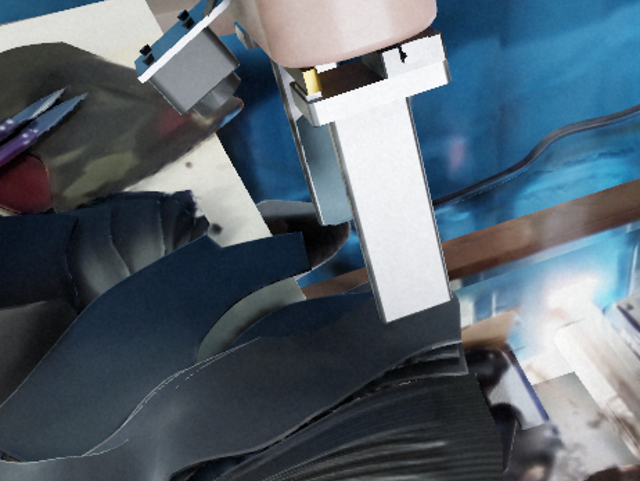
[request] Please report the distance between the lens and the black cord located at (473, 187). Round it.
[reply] ~97 cm
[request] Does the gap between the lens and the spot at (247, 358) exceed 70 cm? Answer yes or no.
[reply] no
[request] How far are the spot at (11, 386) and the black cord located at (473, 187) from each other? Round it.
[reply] ~66 cm
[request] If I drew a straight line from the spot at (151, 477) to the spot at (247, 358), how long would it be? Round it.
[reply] ~7 cm
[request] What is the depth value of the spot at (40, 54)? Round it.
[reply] ~63 cm
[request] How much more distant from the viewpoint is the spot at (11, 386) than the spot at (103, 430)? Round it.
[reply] ~5 cm
